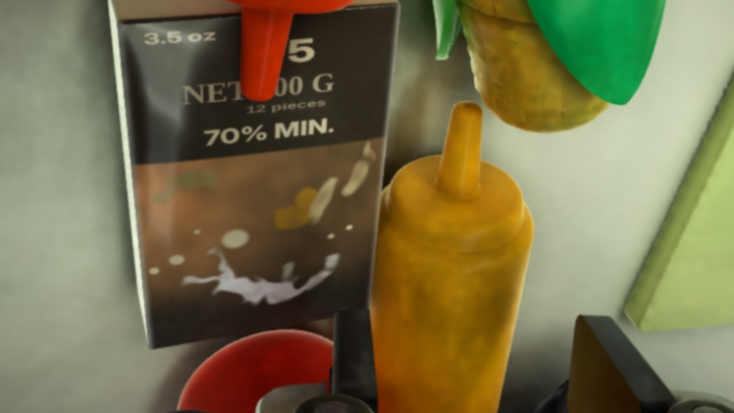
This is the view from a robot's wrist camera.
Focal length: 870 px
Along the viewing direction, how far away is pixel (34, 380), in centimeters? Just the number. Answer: 20.3
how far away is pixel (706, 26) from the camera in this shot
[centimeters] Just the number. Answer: 20.6
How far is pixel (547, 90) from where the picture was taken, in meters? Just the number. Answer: 0.158
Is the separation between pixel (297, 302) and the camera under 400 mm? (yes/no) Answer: Yes
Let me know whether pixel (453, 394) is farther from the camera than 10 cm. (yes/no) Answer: Yes
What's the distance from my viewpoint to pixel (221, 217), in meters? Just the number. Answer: 0.166
